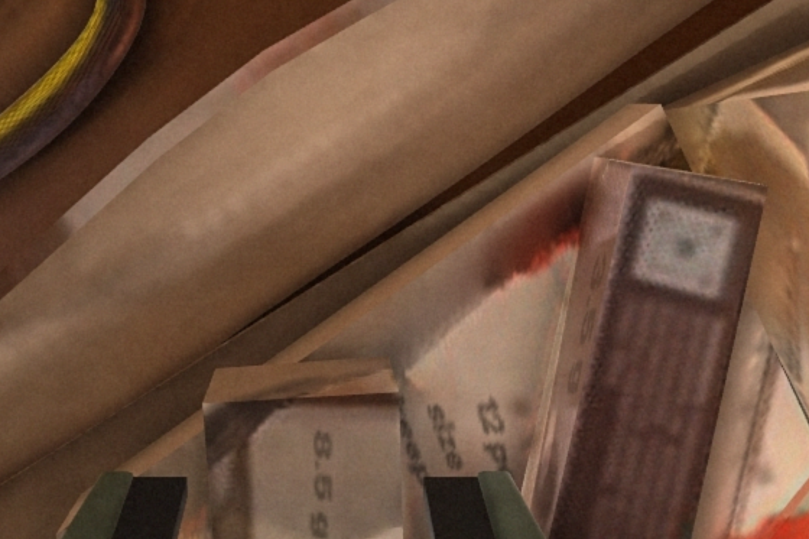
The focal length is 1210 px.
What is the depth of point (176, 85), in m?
0.214
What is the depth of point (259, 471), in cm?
17.0
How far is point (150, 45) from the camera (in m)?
0.213
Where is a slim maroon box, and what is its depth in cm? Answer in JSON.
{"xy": [619, 421], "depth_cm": 16.9}
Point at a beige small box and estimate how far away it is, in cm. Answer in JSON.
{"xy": [301, 489], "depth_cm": 17.0}
